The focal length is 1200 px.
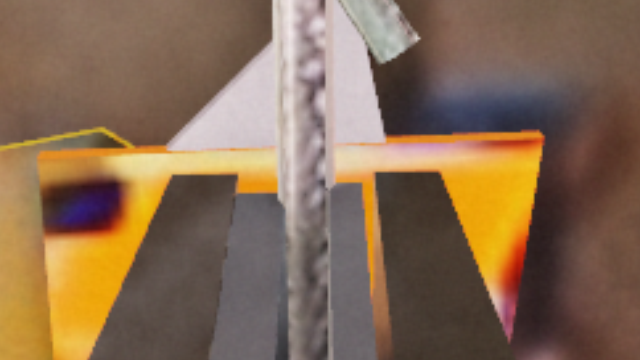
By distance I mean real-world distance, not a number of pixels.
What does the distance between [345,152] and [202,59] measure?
0.047 feet

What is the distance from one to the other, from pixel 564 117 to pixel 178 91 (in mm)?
33

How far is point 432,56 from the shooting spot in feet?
0.330

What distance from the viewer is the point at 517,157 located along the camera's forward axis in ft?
0.333

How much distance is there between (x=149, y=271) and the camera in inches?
2.44

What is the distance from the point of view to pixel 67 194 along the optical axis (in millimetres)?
102

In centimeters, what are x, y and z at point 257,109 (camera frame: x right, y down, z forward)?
(-0.5, -0.6, 10.0)

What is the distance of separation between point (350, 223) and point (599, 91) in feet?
0.143

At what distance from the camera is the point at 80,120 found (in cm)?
10.2

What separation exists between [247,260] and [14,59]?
0.044 m

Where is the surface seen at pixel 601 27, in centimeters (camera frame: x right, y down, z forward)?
(2.4, -1.3, 10.0)

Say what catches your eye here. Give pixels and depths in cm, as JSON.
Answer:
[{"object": "rod", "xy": [387, 33], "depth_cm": 9.7}]

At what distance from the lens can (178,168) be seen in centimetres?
10.1

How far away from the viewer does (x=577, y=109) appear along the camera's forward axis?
103 millimetres

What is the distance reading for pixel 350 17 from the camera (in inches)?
3.80
